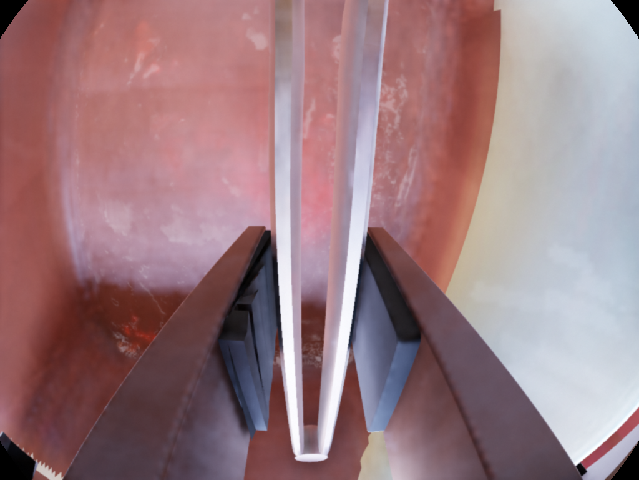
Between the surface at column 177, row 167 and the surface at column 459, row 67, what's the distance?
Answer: around 15.4cm
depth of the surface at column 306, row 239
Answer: around 14.1cm
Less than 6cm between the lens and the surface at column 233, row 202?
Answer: no
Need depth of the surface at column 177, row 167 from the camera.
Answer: around 11.3cm
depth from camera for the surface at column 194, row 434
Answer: around 1.7cm
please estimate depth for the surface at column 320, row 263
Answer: around 14.8cm
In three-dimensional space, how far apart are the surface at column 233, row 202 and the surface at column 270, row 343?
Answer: around 9.2cm
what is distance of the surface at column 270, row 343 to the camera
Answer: around 5.0cm
